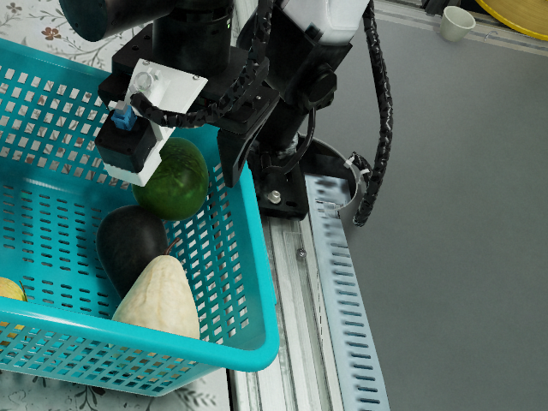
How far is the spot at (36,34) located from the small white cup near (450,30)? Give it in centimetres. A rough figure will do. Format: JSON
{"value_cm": 49}
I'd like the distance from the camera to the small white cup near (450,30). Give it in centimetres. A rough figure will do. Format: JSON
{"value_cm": 133}
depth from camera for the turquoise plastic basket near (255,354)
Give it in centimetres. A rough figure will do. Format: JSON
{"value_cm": 79}
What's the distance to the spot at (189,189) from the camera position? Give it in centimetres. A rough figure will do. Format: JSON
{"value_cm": 89}
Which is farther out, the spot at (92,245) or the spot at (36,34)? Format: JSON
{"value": "spot at (36,34)"}
